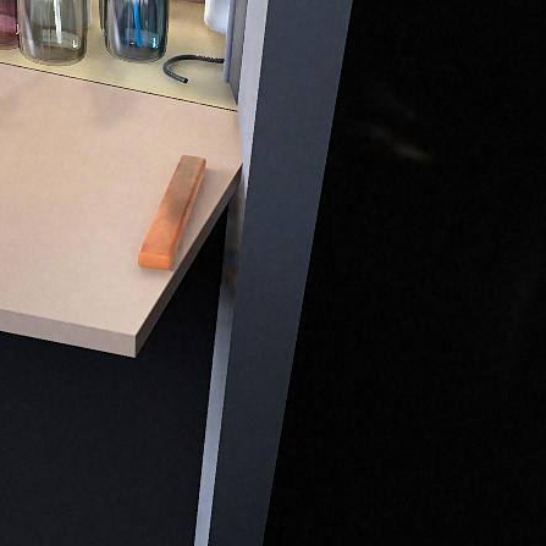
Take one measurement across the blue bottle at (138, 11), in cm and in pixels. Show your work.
Actual size ≈ 7.0 cm
Endpoints: (103, 11), (168, 11)
Apparent size = 168 - 103 = 65 px
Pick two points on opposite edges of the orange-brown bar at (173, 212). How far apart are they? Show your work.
Actual size ≈ 2.2 cm
Endpoints: (159, 207), (188, 218)
Apparent size = √((188 - 159)² + (218 - 207)²) = 31 px
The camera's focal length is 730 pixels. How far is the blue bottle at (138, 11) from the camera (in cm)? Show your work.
Depth = focal length × actual size / apparent size = 730 × 7.0 / 65 = 78.6 cm
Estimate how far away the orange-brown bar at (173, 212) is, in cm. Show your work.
Depth = focal length × actual size / apparent size = 730 × 2.2 / 31 = 51.8 cm
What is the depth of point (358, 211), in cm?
88.6
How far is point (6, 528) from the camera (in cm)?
115.8
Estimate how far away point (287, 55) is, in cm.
56.7
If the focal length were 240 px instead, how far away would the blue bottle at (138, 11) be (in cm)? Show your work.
Depth = focal length × actual size / apparent size = 240 × 7.0 / 65 = 25.8 cm
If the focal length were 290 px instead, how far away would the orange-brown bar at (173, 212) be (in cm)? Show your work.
Depth = focal length × actual size / apparent size = 290 × 2.2 / 31 = 20.6 cm
